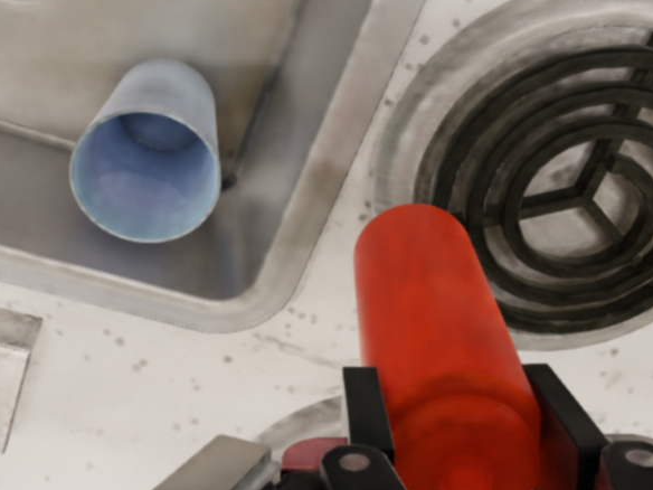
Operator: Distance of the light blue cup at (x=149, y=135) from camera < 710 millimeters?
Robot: Yes.
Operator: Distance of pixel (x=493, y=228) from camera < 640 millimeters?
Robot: Yes.
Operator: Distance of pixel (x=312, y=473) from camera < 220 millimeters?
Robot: Yes.
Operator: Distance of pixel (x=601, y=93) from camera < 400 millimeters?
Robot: Yes.
